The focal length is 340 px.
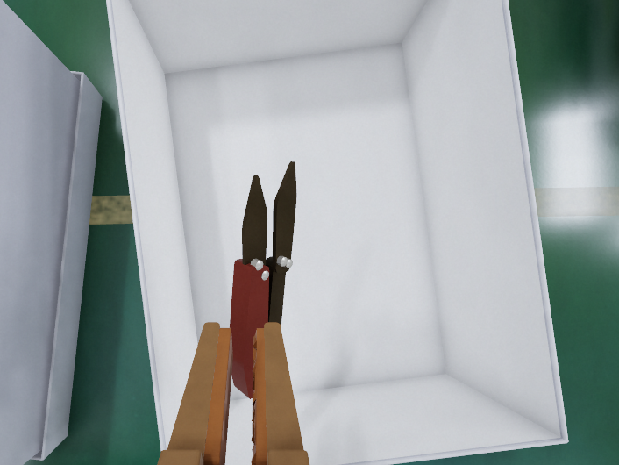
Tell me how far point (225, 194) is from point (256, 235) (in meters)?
0.188

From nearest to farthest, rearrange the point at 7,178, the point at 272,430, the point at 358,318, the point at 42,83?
the point at 272,430 < the point at 7,178 < the point at 42,83 < the point at 358,318

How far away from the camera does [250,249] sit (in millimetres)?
128

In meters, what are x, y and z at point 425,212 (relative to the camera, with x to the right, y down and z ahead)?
(0.099, -0.015, 0.328)

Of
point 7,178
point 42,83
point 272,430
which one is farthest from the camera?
point 42,83

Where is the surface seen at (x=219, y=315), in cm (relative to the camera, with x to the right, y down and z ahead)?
(-8.1, 7.5, 29.2)

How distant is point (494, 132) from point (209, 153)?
0.213 metres

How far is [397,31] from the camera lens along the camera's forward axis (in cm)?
32.7

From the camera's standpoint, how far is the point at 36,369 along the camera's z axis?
8.82 inches

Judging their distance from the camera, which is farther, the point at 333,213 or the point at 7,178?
the point at 333,213

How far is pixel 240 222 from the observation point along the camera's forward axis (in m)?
0.304

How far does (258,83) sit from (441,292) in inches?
9.62

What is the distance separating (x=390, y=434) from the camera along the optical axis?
21.2cm

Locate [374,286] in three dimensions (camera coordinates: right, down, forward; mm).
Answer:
(55, 50, 315)

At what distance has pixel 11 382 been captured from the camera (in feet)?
0.651

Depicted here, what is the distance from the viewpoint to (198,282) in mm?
293

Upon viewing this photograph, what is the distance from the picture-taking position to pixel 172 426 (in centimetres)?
18.4

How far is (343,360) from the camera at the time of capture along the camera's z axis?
30.3cm

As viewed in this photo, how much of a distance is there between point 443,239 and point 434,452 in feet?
0.540

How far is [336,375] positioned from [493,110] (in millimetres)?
227

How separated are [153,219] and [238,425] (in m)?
0.159

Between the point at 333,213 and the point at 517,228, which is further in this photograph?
the point at 333,213

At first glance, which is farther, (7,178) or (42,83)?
(42,83)
